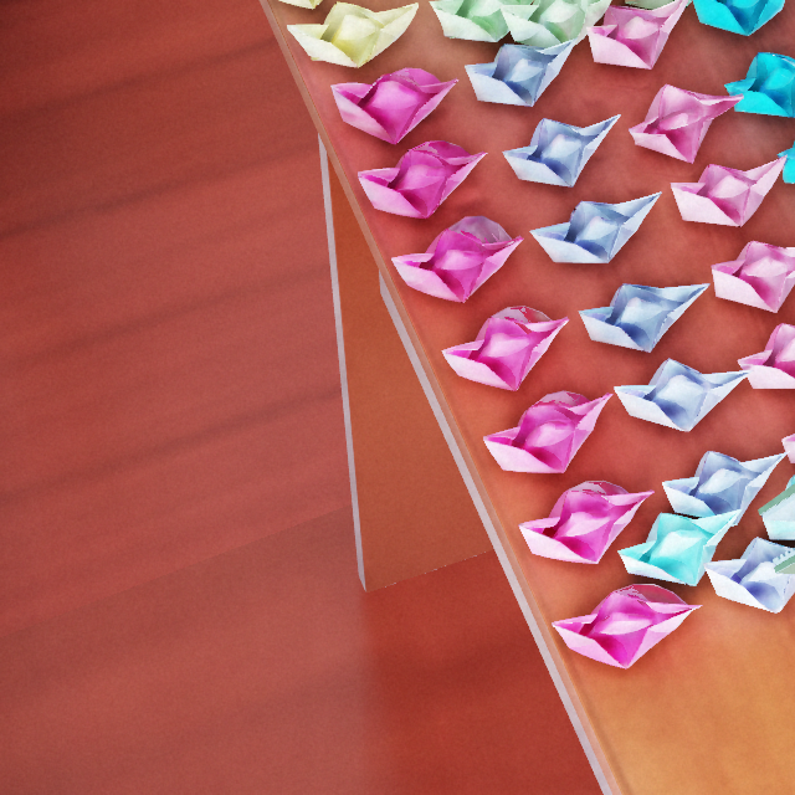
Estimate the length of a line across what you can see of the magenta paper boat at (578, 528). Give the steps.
Physical span ≈ 5.8 cm
Edges: (541, 555), (629, 493)
Apparent span = √((629 - 541)² + (555 - 493)²) = 108 px
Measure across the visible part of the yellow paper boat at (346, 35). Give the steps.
Physical span ≈ 6.5 cm
Edges: (293, 35), (399, 35)
Apparent span = 399 - 293 = 106 px
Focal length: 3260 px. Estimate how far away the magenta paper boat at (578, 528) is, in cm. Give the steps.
Depth = focal length · physical span / apparent span = 3260 · 5.8 / 108 = 175.1 cm
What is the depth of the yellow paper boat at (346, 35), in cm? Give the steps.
Depth = focal length · physical span / apparent span = 3260 · 6.5 / 106 = 199.9 cm
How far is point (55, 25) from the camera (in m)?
2.90
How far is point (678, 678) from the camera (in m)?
1.74
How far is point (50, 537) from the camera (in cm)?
262.4
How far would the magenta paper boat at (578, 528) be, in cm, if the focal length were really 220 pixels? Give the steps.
Depth = focal length · physical span / apparent span = 220 · 5.8 / 108 = 11.8 cm
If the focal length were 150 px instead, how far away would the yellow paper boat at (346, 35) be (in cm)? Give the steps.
Depth = focal length · physical span / apparent span = 150 · 6.5 / 106 = 9.2 cm
